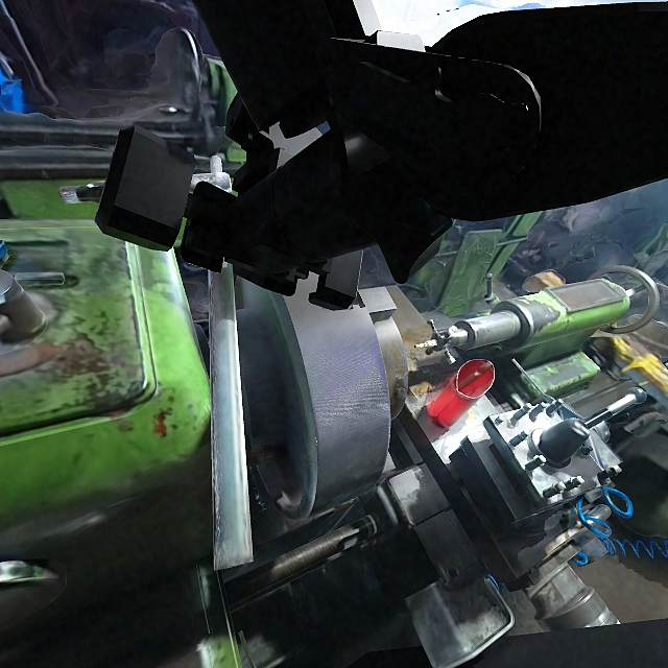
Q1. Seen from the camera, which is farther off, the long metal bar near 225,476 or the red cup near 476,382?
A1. red cup

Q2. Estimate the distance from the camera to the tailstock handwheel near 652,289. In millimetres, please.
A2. 910

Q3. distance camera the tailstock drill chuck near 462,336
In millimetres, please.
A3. 700

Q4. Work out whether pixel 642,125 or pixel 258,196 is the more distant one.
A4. pixel 258,196

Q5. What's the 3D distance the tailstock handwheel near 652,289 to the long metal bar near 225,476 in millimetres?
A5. 1160

